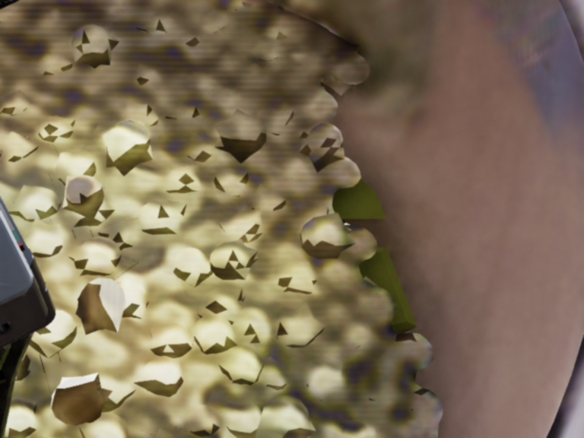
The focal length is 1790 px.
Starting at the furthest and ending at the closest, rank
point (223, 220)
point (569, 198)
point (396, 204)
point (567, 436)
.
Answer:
point (396, 204) > point (223, 220) > point (569, 198) > point (567, 436)

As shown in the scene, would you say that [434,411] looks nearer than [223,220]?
Yes

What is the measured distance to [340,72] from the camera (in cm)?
61.4

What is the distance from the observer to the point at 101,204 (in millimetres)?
571

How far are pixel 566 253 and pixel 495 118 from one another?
0.07m

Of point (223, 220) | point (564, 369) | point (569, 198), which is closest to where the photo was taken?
point (564, 369)

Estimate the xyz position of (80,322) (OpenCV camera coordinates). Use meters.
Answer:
(-0.064, 0.031, 0.541)

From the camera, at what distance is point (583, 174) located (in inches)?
18.92

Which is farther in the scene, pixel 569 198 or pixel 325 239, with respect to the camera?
pixel 325 239

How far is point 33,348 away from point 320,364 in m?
0.09

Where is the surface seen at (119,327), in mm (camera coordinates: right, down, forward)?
(-52, 33, 540)

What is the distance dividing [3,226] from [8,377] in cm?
7.1

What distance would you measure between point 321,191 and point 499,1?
0.09 m

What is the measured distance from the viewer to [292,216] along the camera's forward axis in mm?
577

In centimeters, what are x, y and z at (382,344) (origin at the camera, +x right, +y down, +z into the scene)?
(2.8, 3.8, 54.5)

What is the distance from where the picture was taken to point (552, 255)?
1.683 feet

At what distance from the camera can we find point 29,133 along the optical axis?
2.010ft

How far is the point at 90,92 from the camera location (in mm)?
627

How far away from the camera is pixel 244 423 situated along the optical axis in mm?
518

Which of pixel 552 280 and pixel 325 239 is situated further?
pixel 325 239

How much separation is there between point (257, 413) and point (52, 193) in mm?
109

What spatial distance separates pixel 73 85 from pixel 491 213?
0.16 meters

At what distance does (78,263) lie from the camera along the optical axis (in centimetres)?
55.2
